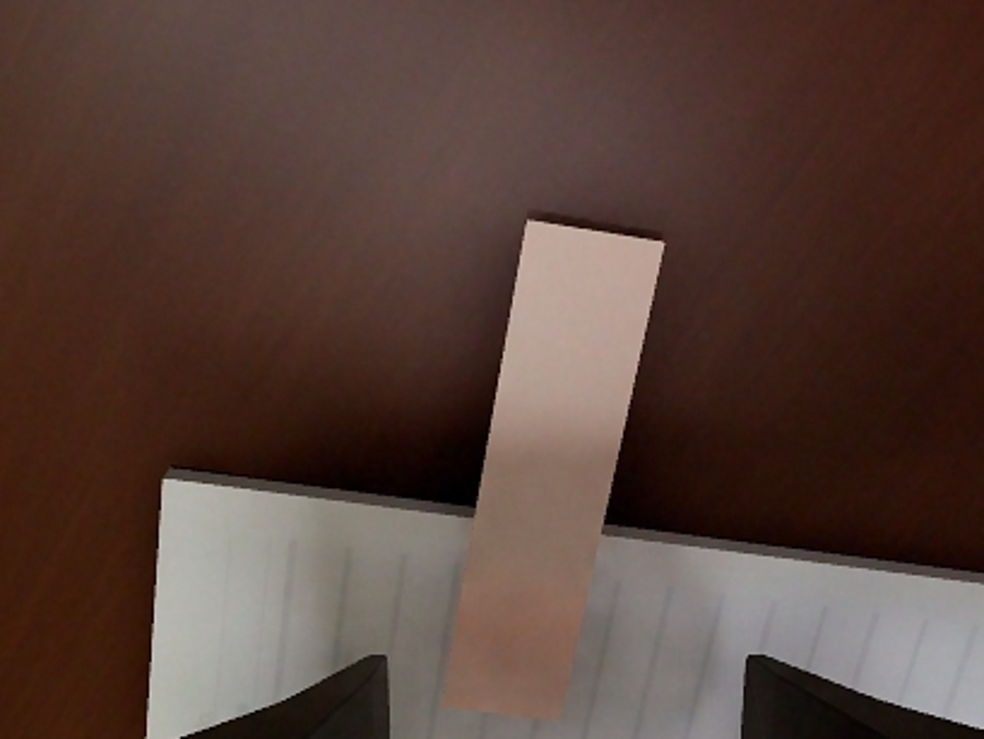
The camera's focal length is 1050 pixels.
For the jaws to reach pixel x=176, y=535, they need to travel 5.6 cm to the left, 2.2 cm up and 0.7 cm forward.
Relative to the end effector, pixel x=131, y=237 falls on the left.
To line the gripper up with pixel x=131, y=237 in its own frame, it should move 5.9 cm to the left and 6.4 cm up.
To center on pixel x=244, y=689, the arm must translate left.
